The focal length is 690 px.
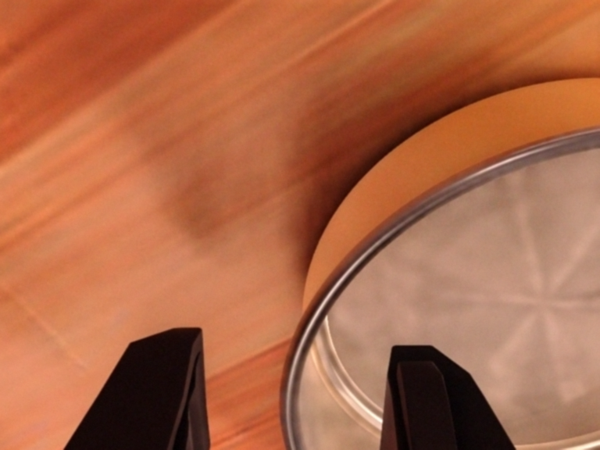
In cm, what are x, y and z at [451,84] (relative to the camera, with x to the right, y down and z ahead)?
(2.4, -2.3, 11.0)

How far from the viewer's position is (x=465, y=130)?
0.333ft

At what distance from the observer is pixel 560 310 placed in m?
0.134

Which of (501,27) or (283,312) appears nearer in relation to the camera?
(501,27)

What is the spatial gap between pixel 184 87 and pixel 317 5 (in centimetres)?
2.5

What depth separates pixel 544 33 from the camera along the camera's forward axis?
0.348 ft

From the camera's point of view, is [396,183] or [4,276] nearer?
[396,183]

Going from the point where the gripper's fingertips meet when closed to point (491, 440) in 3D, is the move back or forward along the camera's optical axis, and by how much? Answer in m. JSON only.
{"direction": "back", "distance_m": 0.021}

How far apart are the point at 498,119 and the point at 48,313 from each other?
9.2 cm

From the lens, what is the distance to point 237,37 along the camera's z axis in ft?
0.348

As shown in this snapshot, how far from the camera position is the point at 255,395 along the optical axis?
0.148 m

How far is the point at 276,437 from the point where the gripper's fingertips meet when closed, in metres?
0.053

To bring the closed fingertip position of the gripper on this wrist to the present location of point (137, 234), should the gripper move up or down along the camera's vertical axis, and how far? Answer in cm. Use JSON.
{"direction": "up", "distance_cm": 2.5}

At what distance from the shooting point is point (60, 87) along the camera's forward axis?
110 mm

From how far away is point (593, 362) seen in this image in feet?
0.463

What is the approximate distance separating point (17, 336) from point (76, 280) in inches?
0.79

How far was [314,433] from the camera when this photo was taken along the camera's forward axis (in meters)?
0.123

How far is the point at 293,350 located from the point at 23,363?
70 mm

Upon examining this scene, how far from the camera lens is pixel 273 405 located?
149 millimetres

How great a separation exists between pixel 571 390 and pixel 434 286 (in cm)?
4.2

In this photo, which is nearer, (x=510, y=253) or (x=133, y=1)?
(x=133, y=1)

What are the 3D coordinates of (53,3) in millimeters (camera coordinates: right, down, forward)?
(-37, -33, 103)

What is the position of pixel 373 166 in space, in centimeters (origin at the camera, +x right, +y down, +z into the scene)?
(1.3, -1.0, 11.8)

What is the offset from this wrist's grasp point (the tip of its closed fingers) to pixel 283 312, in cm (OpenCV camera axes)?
(-0.2, -1.0, 2.9)

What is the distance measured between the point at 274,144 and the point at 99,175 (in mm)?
31
